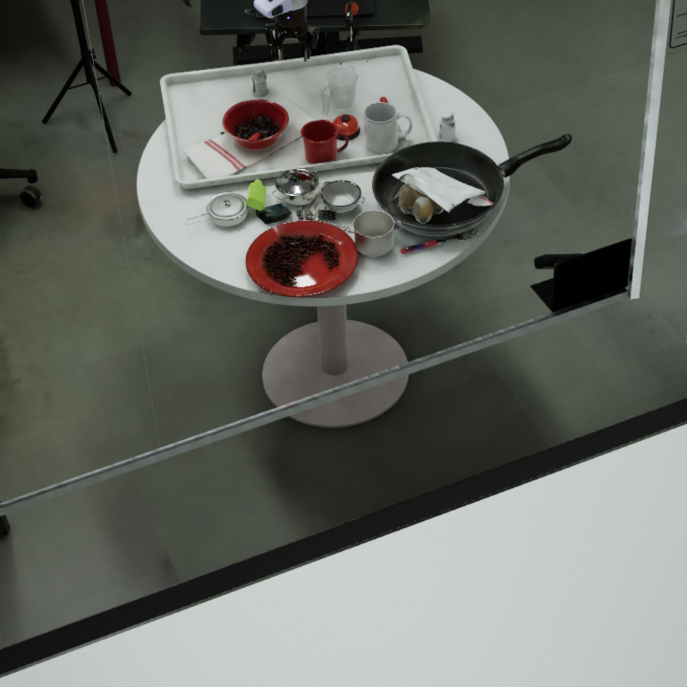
[request] Guess how far the clear pitcher located at (341, 76) is from the lens. I need it in metres. Tell me briefly.
[reply] 4.5 m.
[request] Say how much deeper the point at (88, 115) sits than the red plate located at (313, 272). I need it in metres. Tell me briefly.
[reply] The gap is 1.6 m.
[request] From this vantage point, how far off is the point at (19, 15)? I need it in metres. Tell me briefly.
[reply] Estimated at 6.1 m.
[request] Judging from the image, how far is the red plate located at (313, 272) from the clear pitcher located at (341, 76)? I need it in metres. Tell me briefly.
[reply] My estimate is 0.7 m.
[request] Distance from the point at (30, 343) to the red mug located at (315, 153)? I need it in metres. Tell me briefly.
[reply] Straight line: 1.2 m.
